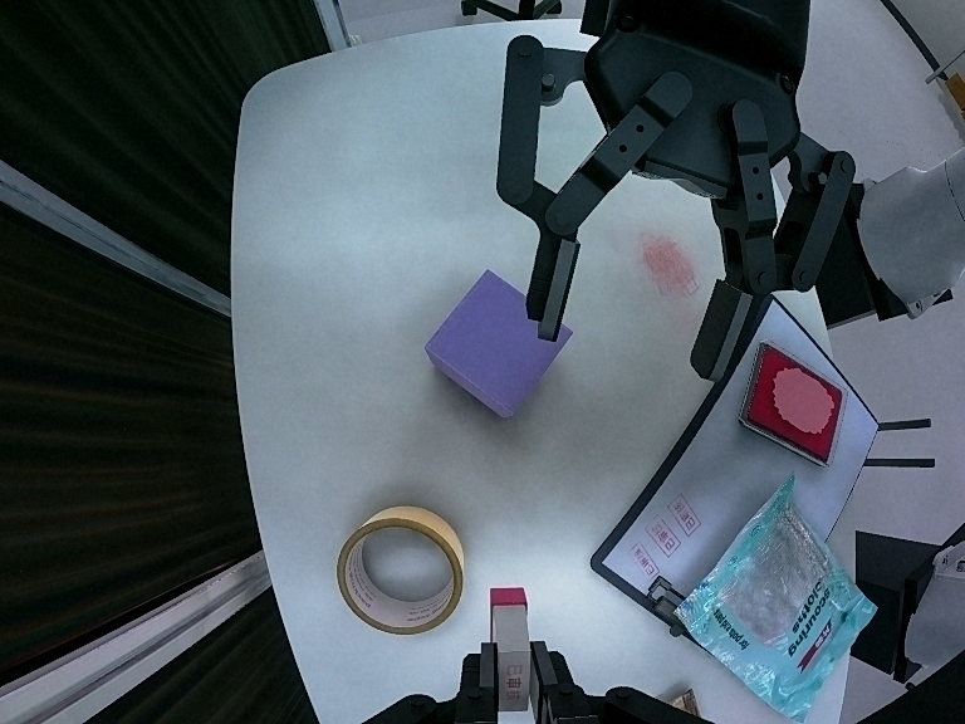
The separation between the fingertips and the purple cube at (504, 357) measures 17.9 centimetres.
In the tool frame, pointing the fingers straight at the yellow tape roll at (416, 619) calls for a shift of 5.9 centimetres left and 4.1 centimetres down.
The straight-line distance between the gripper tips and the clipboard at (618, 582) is 19.6 centimetres.
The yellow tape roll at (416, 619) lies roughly 14.8 centimetres from the fingertips.
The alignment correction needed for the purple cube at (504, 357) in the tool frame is 0.1 centimetres right and 14.3 centimetres up.
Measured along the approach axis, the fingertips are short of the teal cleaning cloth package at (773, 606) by 14.4 centimetres.
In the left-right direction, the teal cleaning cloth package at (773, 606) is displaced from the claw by 24.2 centimetres right.
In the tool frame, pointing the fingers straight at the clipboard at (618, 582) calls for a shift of 9.7 centimetres right and 3.1 centimetres down.
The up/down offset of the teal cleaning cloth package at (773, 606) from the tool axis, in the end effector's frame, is 7.1 centimetres down.
